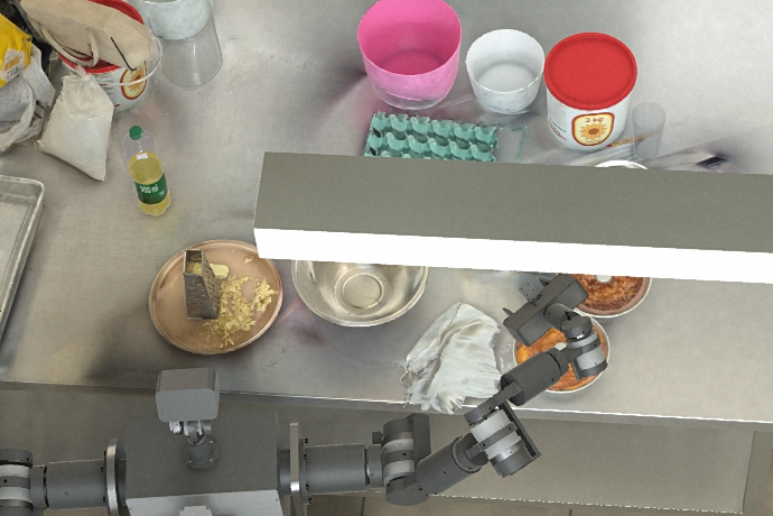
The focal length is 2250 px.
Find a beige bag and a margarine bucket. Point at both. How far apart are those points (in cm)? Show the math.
Beige bag: at (84, 20), depth ≈ 471.6 cm
Margarine bucket: at (590, 100), depth ≈ 472.0 cm
Difference across the image ≈ 107.5 cm
Depth difference = 472.0 − 471.6 = 0.4 cm
Straight-line distance = √(difference across the image² + depth difference²) = √(107.5² + 0.4²) = 107.5 cm
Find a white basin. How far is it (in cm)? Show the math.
Location: (514, 63)
Edge pixels: (505, 29), (505, 113)
Apparent size = 113 − 29 = 84 px
Real size ≈ 18.5 cm
Distance from the camera = focal length × real size / apparent size = 2250 × 18.5 / 84 = 495.5 cm
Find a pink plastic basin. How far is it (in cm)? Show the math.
Location: (406, 79)
Edge pixels: (362, 54), (459, 54)
Apparent size = 459 − 362 = 97 px
Real size ≈ 20.8 cm
Distance from the camera = focal length × real size / apparent size = 2250 × 20.8 / 97 = 482.5 cm
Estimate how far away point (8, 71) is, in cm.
479.8
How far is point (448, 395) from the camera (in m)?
4.569
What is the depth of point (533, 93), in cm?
490.2
